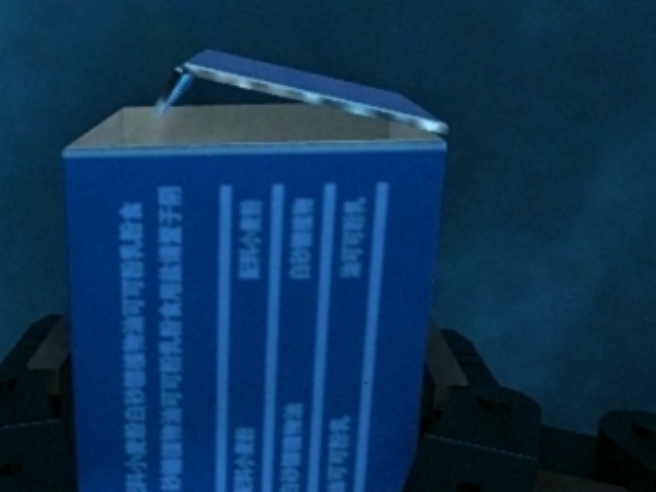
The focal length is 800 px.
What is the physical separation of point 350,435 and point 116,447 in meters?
0.034

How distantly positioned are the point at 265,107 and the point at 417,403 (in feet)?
0.204

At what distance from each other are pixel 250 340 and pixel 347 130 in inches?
2.10

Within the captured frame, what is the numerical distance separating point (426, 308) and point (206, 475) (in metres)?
0.041

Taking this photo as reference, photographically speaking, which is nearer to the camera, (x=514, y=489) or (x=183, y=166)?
(x=514, y=489)

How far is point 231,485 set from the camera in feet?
0.394

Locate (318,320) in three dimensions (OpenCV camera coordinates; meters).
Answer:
(-0.002, 0.010, 0.114)

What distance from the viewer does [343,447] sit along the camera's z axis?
120mm

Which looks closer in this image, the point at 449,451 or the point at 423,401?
the point at 449,451

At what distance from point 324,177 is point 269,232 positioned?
11mm

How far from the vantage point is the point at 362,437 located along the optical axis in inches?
4.70

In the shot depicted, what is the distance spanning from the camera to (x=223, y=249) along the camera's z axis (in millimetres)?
110

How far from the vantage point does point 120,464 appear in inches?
4.65

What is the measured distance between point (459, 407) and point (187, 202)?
0.045 m

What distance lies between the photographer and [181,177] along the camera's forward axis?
10.6cm

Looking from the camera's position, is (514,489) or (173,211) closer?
(514,489)

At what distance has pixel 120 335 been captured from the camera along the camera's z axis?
0.112 meters

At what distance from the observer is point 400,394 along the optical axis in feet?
0.386

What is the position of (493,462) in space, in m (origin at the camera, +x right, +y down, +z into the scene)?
(0.017, 0.023, 0.087)

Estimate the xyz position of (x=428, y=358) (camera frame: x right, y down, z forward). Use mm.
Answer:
(15, 17, 127)

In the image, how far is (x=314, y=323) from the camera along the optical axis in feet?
0.373
